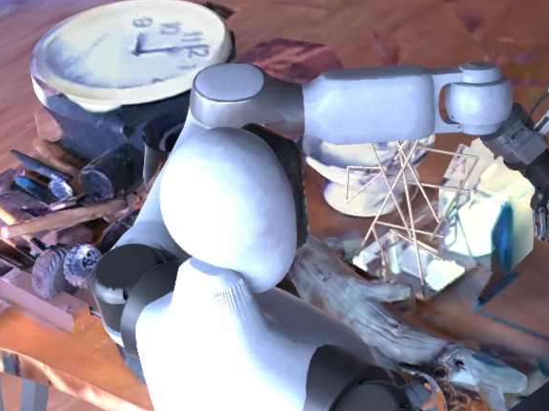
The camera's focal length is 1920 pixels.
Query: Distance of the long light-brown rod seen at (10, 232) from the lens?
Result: 3.16 m
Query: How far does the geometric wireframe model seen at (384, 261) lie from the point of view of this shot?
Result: 3.09 m
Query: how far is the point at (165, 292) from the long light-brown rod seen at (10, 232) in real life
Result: 0.87 m
